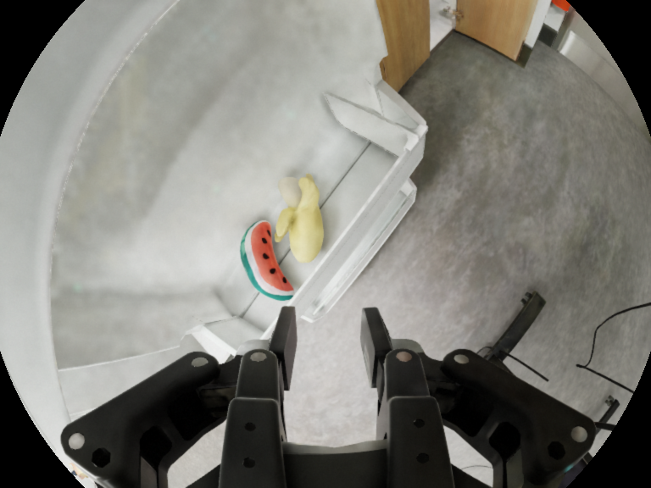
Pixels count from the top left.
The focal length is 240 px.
Input: How far is the yellow banana toy seen at (309, 233) from where the picture was taken?
a: 551 mm b: 977 mm c: 311 mm
Output: c
Input: Work out how far the spot at pixel (213, 441) is from the camera's viewpoint.
a: 1048 mm b: 496 mm
Output: a
Input: Is the spot at pixel (456, 198) at less than 360 mm from the camera?
a: No b: Yes
Output: a
Input: How far is it from the spot at pixel (408, 357) over to the yellow banana toy seen at (309, 233)?
a: 137 mm b: 255 mm c: 74 mm
Output: b
Input: Which sits further from the lens, the spot at pixel (483, 215) or the spot at pixel (408, 357)?
a: the spot at pixel (408, 357) b: the spot at pixel (483, 215)
Output: b
